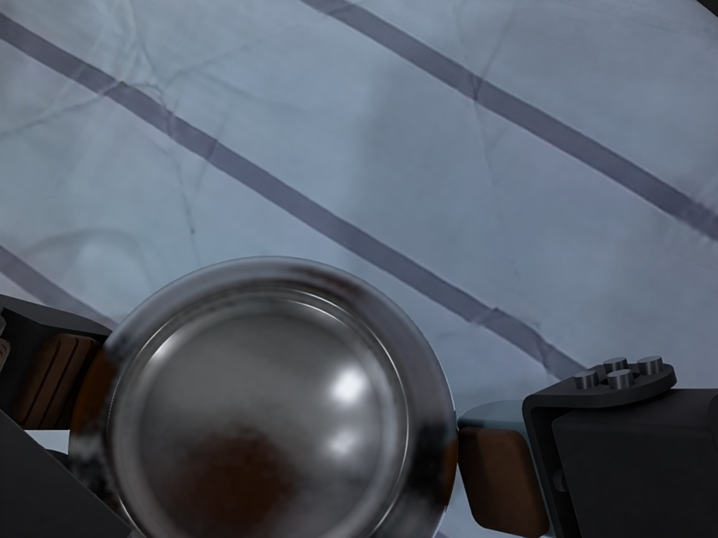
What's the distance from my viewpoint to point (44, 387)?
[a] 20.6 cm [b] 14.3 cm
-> b
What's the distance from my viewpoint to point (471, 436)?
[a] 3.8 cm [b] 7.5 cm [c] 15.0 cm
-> c
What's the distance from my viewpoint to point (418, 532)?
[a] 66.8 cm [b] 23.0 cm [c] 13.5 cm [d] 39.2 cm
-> c
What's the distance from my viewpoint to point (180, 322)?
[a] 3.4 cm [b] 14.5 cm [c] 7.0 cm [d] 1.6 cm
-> b
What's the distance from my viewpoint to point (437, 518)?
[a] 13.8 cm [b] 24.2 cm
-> a
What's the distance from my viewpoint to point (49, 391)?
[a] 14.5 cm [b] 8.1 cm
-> a
